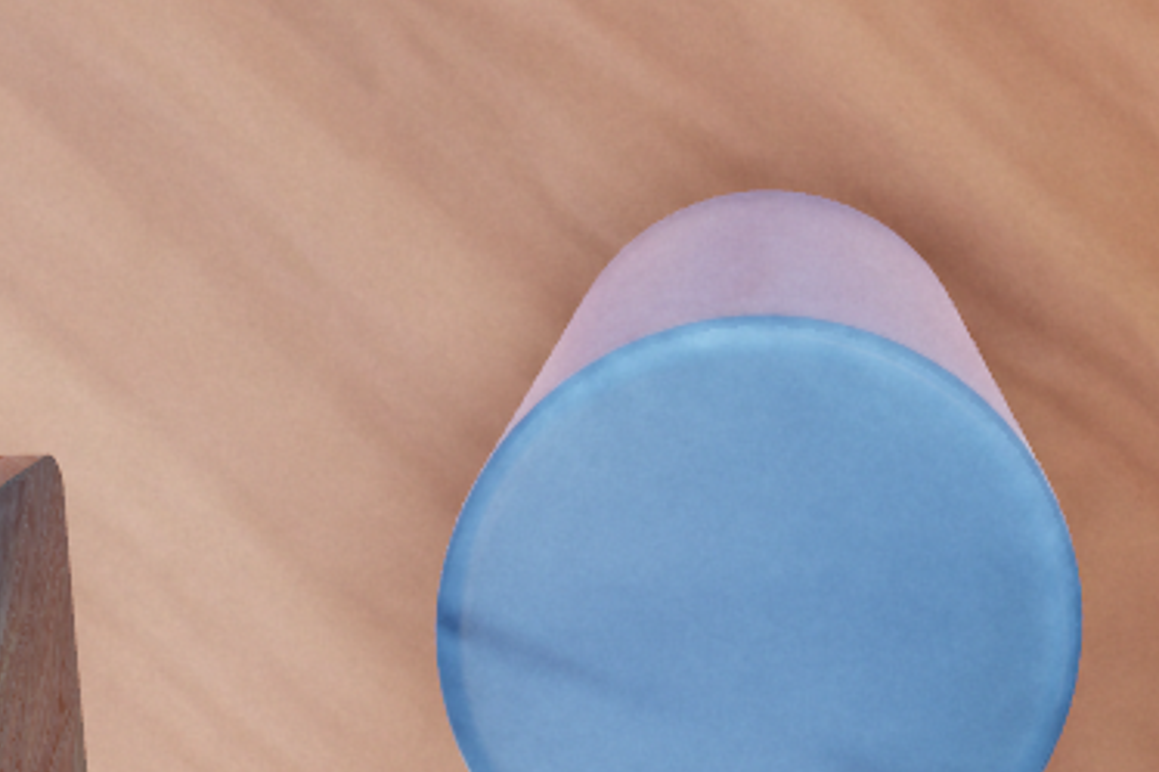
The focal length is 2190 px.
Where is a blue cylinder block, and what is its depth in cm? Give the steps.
Pixel: (813, 674)
Endpoints: (508, 425), (1053, 750)
Span in pixels = sqrt((1053 - 508)^2 + (750 - 425)^2) = 635 px
Physical span: about 2.9 cm
Distance from the camera = focal length * physical span / span in pixels = 2190 * 2.9 / 635 = 10.0 cm
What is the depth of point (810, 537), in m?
0.098
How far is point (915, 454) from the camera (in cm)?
9.7
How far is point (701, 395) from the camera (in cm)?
9.7
